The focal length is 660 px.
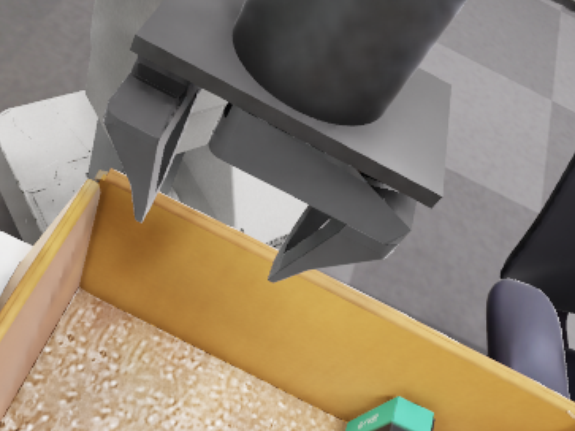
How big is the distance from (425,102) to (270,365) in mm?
462

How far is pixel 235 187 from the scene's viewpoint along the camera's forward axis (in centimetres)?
118.0

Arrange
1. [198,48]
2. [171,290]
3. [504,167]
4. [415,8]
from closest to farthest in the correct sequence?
[415,8] → [198,48] → [171,290] → [504,167]

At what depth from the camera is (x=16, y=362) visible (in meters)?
0.513

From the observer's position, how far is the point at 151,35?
190 millimetres

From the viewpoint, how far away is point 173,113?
0.217 m

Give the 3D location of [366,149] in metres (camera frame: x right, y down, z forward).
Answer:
(0.023, -0.020, 0.200)

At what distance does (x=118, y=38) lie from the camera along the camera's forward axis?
2.945 ft

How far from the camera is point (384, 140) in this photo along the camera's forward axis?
20.8 centimetres

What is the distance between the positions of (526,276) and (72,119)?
896 mm

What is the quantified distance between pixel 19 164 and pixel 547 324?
0.952 meters

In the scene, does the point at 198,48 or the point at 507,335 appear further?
the point at 507,335

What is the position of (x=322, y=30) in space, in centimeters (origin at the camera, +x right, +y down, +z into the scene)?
(0.9, -5.0, 17.9)

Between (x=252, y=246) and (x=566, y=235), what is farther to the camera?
(x=566, y=235)

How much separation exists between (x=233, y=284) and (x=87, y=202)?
143 millimetres

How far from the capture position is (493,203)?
1960mm

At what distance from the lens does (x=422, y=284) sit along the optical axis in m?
1.732
